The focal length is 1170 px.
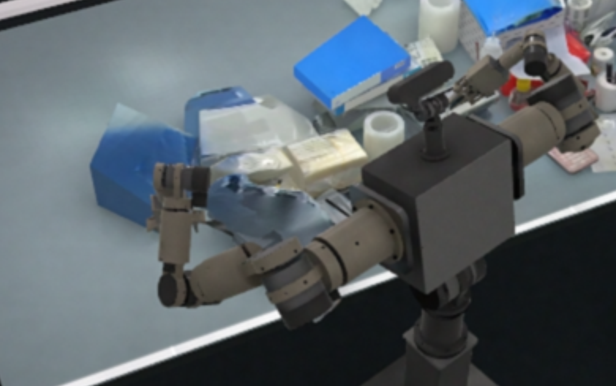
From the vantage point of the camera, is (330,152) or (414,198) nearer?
(414,198)

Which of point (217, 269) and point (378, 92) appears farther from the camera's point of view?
point (378, 92)

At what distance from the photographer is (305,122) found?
3.287 meters

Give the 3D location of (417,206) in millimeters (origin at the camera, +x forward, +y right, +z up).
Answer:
(2429, 229, -28)

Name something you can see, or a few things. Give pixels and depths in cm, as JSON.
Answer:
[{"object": "blue folder", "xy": [525, 2], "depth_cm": 349.8}]

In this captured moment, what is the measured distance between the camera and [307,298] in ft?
7.761

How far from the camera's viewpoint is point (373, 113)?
3.245 meters

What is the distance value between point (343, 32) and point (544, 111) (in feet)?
2.800

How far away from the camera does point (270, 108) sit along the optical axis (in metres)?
3.323

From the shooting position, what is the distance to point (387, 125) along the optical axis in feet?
10.718

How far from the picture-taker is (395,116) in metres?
3.234

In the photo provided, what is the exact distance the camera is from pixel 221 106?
3.322 m

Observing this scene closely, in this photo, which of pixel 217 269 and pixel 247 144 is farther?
pixel 247 144

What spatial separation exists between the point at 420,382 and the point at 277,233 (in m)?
0.527

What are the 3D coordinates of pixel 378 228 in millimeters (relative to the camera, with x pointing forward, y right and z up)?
(2454, 148, -75)

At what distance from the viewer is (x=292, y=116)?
3303 mm

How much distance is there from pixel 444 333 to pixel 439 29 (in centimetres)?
112.4

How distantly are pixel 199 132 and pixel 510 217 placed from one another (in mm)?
995
